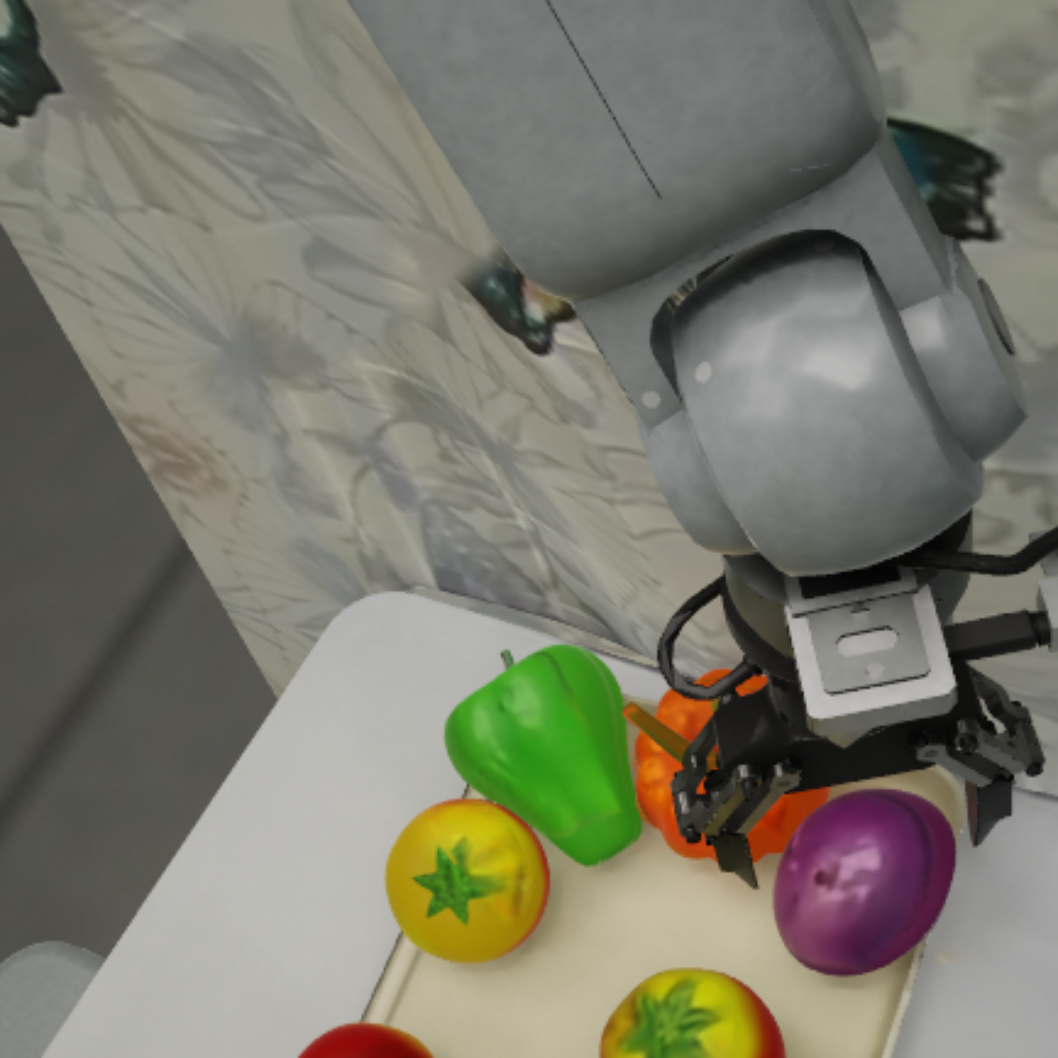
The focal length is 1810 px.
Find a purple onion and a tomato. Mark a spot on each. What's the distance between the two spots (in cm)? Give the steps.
Purple onion: pixel (856, 910), depth ≈ 71.9 cm
Tomato: pixel (441, 893), depth ≈ 77.7 cm
Gap across the image ≈ 16.3 cm
Depth gap = 77.7 - 71.9 = 5.8 cm
Distance = √(gap across the image² + depth gap²) = √(16.3² + 5.8²) = 17.3 cm
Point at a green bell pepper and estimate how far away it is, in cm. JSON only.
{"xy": [538, 707], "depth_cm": 78.4}
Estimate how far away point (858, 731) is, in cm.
52.1
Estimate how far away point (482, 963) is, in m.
0.812
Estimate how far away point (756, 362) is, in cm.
46.5
